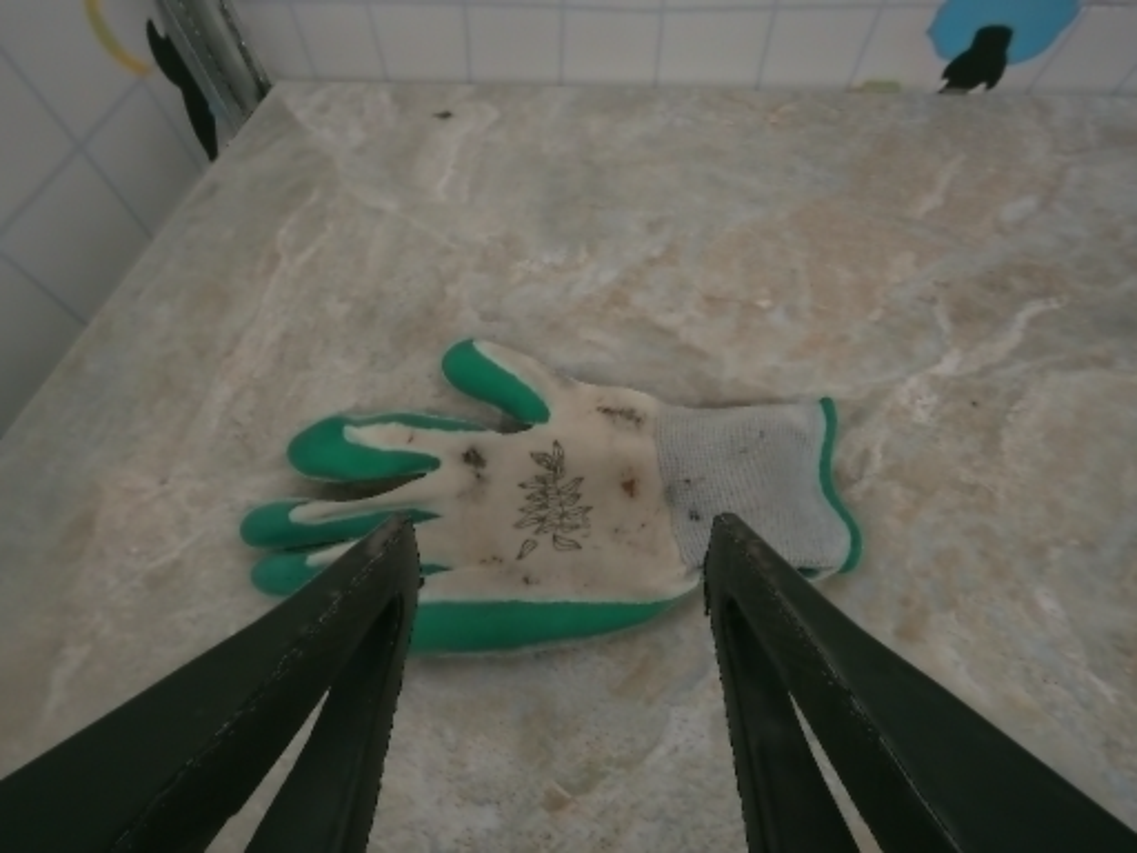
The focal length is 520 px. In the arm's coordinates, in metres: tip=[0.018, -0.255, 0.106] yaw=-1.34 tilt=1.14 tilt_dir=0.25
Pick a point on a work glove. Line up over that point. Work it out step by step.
Work glove: pixel (571, 543)
Going straight down, the gripper lands at: (574, 630)
Error right in the image ≈ -0.001 m
Error up in the image ≈ 0.028 m
Image right, in the arm's axes = (cos(yaw), sin(yaw)) = (cos(-1.34), sin(-1.34)) = (0.229, -0.973)
Image up, in the arm's axes = (-sin(yaw), cos(yaw)) = (0.973, 0.229)
Move = error right × image right + error up × image up = -0.001 × (0.229, -0.973) + 0.028 × (0.973, 0.229) = (0.027, 0.007) m
Target = tip + move = (0.018, -0.255) + (0.027, 0.007) = (0.045, -0.248) m
Length of the move = √(0.027² + 0.007²) = 0.028 m
Lined up before moving (within 0.02 m)? 0.028 ≥ 0.02, so no
